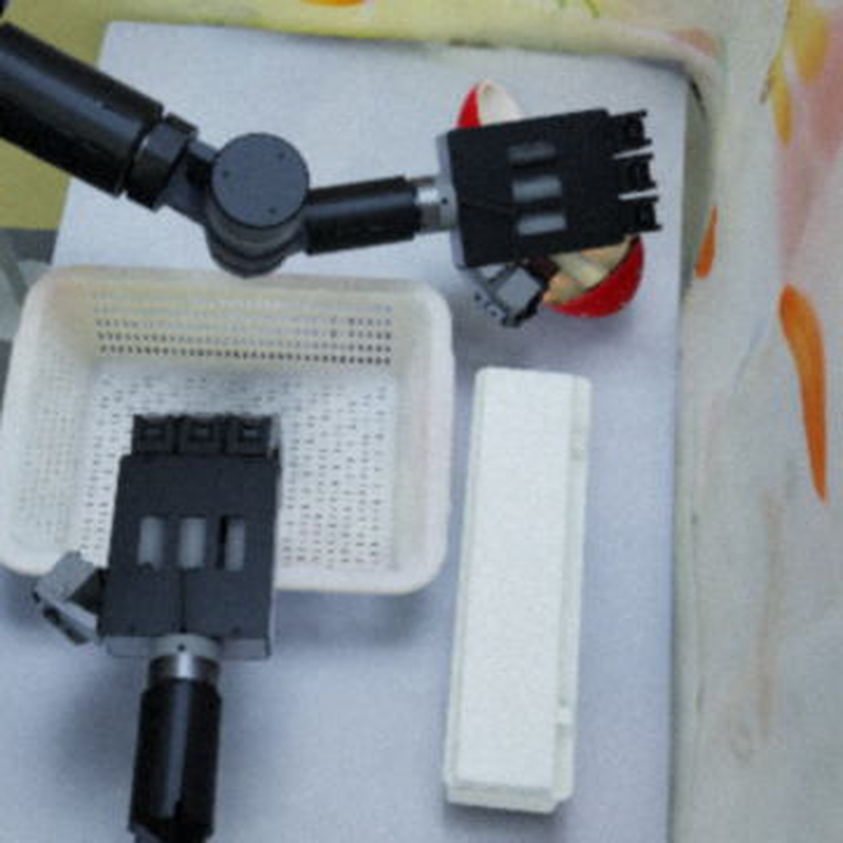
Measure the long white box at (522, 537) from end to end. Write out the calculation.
Physical size ≈ 34.3 cm
Edges: (506, 807), (532, 370)
Size in the image = sqrt((532 - 506)^2 + (807 - 370)^2) = 438 px
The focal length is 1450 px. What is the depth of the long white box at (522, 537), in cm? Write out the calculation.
Depth = focal length * physical size / size in the image = 1450 * 34.3 / 438 = 113.6 cm
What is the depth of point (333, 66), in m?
1.418
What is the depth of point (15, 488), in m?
1.120
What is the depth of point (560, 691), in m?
1.077
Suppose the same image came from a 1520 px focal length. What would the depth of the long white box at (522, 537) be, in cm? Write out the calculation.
Depth = focal length * physical size / size in the image = 1520 * 34.3 / 438 = 119.0 cm
